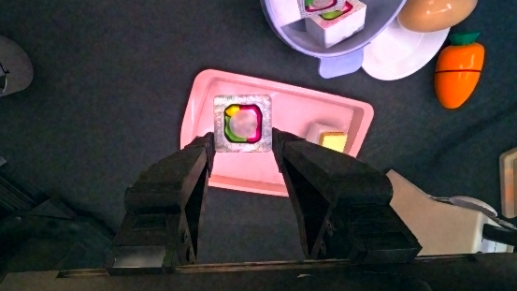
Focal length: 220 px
hmm, the carrot seen at <452, 94>... left of my hand or right?
Answer: right
What lateral correction lines the TCP up with the egg seen at <420, 10> in centimetres?
Answer: right: 16.1cm
In the approach direction, what's the distance between the fingertips and the carrot seen at <452, 94> in centimetres?
Answer: 9.2cm
Estimate depth: the egg seen at <420, 10>. Report lengths in centimetres.
Answer: 19.1cm
